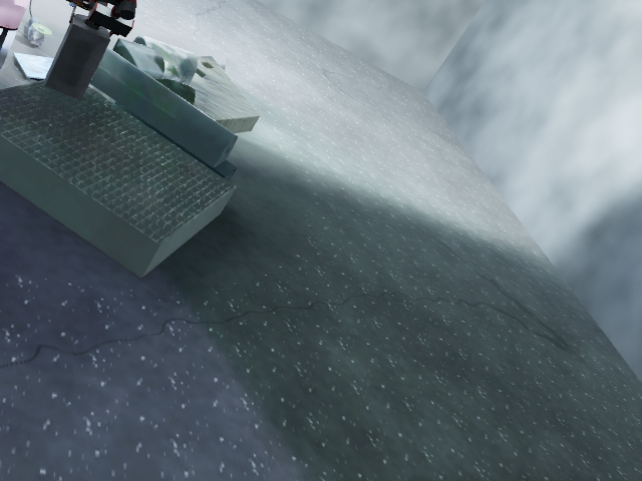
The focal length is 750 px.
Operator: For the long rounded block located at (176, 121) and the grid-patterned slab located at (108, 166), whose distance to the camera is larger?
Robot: The long rounded block
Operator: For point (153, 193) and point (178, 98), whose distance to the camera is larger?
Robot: Point (178, 98)
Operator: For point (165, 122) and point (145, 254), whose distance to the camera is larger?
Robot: Point (165, 122)
